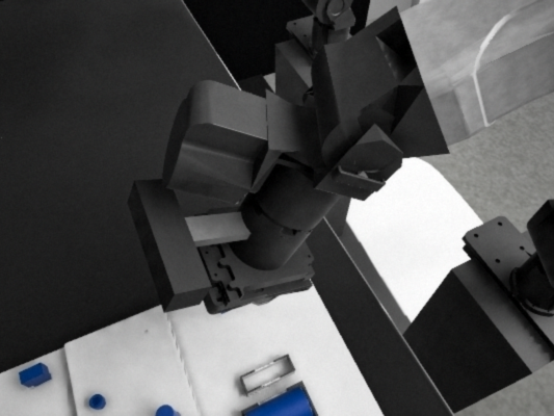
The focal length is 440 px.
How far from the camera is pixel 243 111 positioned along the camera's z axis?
0.255 metres

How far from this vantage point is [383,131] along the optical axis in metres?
0.223

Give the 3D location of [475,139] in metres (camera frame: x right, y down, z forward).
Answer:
(0.846, -0.290, 1.837)

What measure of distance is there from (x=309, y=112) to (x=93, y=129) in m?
0.486

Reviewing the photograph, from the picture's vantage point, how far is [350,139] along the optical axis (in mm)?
231

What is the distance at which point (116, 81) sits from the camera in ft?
2.388

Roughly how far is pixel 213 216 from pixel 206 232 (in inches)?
0.63

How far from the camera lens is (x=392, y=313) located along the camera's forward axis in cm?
109.9

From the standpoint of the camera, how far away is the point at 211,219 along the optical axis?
315 millimetres

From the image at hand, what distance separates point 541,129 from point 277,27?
1.230 m

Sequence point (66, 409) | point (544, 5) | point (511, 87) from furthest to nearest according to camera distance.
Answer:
point (66, 409) > point (511, 87) > point (544, 5)

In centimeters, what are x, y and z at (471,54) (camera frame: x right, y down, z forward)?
(9.0, -7.1, 19.9)

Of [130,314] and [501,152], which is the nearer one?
[130,314]

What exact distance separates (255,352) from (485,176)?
1.545 metres

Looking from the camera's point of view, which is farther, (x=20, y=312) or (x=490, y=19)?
(x=20, y=312)

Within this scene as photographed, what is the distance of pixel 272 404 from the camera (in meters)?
0.417

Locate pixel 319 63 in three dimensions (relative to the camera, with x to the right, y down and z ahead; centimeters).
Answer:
(2.5, -8.5, 25.6)

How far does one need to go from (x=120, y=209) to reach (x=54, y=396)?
233 millimetres

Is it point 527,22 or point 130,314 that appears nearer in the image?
point 527,22

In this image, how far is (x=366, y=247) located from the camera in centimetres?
120.6

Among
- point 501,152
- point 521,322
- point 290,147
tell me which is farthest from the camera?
point 501,152

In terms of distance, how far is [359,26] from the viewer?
2.070 metres

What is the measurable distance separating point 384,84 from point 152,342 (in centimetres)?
37.0
